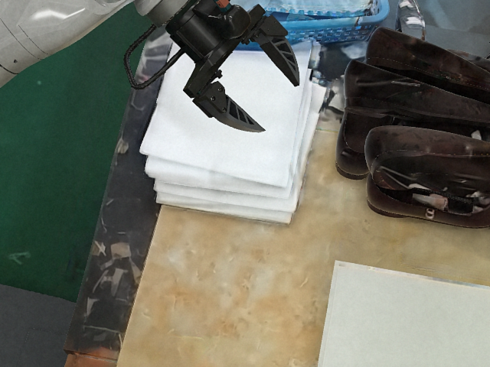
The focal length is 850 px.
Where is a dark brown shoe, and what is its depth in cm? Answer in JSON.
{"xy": [365, 95], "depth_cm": 120.7}
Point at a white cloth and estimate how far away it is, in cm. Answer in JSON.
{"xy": [155, 167], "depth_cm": 128.3}
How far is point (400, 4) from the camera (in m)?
1.38
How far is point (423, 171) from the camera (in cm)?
118.3
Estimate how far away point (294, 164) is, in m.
1.28
